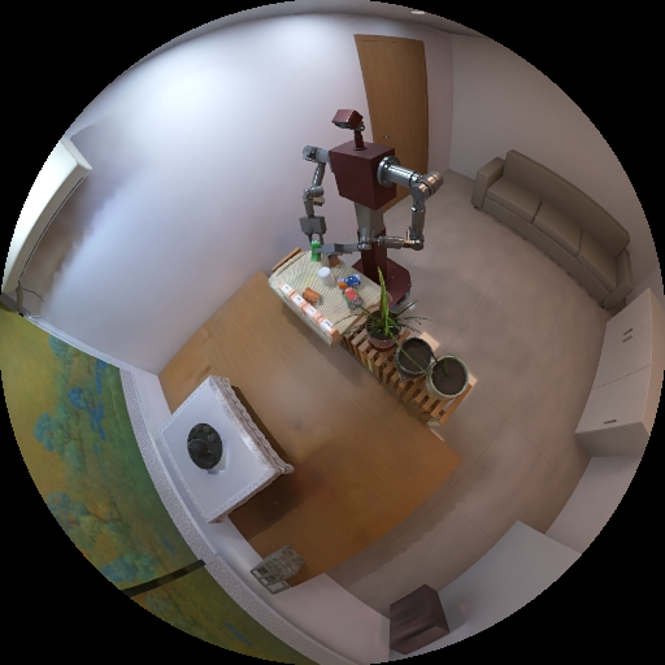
- distance the potted plant @ (382, 324) to the pale green pot @ (448, 370) (centimetres): 35.7
- the pale green pot @ (448, 370) depth from viewpoint (centimetres): 88.2
- greater camera distance (pixel (320, 157), pixel (314, 270)): pixel (314, 270)
- pixel (209, 175) depth value (centimetres): 107.9
